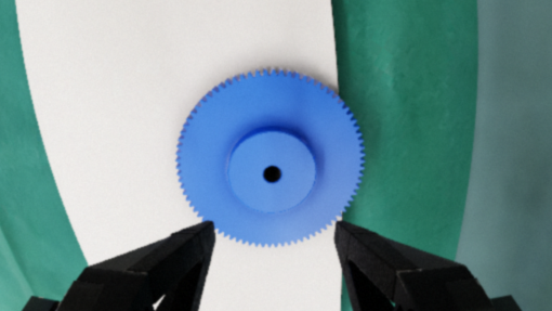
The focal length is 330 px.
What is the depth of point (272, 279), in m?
0.259
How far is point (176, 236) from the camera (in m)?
0.129
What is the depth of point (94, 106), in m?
0.202
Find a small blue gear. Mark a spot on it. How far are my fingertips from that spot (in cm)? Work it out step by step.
Where the fingertips would meet: pixel (272, 232), depth ≈ 15.5 cm
Small blue gear: pixel (255, 157), depth ≈ 19.2 cm
Ahead = object depth − fingertip depth = 19.2 − 15.5 = 3.7 cm
Right of the fingertips ≈ -0.8 cm
Down from the fingertips ≈ -3.6 cm
Distance = √(ahead² + right² + down²) = √(3.7² + (-0.8)² + (-3.6)²) = 5.2 cm
